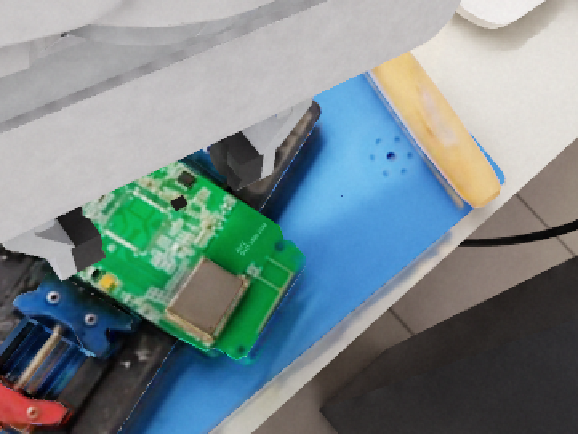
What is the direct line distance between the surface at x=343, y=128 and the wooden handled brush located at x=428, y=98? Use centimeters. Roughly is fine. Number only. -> 4
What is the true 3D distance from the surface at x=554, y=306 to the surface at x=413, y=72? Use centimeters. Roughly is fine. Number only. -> 30
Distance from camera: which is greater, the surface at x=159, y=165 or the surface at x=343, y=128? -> surface at x=343, y=128
